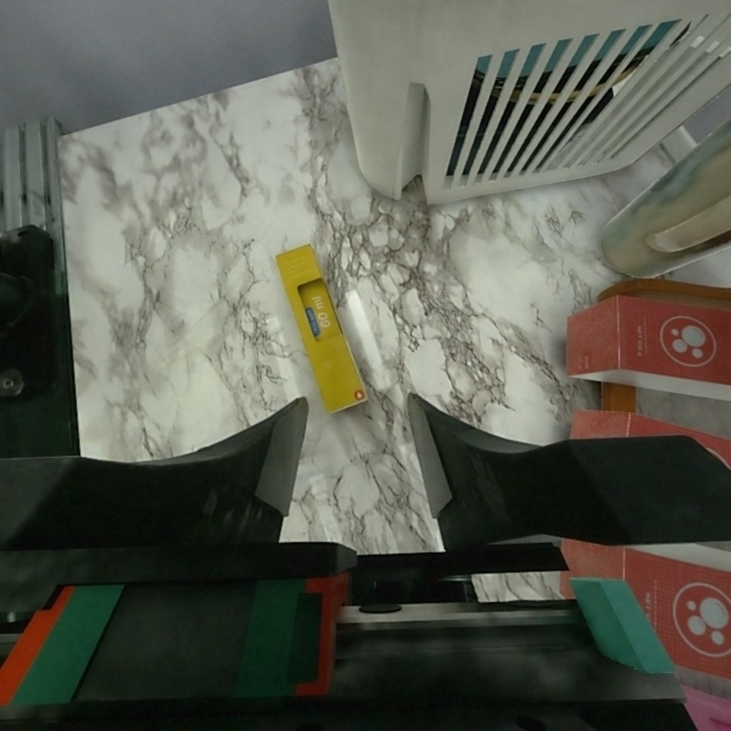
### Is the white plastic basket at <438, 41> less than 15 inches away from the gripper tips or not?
yes

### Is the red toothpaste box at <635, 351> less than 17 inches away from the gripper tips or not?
yes

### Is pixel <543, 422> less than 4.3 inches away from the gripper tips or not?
no

